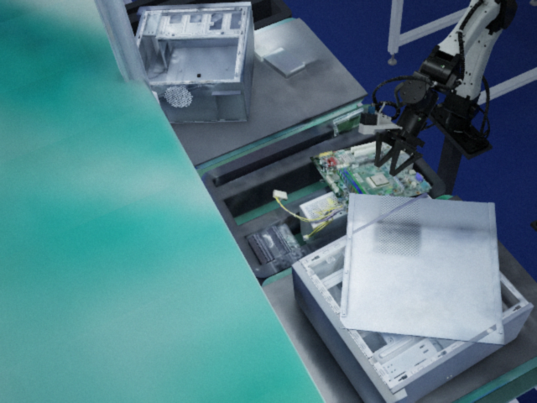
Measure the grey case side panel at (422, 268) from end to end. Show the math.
Actual span ≈ 33.0 cm
Edges: (344, 262), (499, 274)
Apparent span = √((499 - 344)² + (274 - 262)²) = 155 px
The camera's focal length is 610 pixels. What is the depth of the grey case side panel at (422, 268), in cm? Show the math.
Distance = focal length · actual span / apparent span = 610 · 33.0 / 155 = 129.9 cm
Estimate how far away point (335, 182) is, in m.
1.66
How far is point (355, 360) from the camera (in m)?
1.24
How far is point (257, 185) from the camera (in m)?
1.73
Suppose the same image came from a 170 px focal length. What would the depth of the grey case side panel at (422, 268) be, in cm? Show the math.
Distance = focal length · actual span / apparent span = 170 · 33.0 / 155 = 36.2 cm
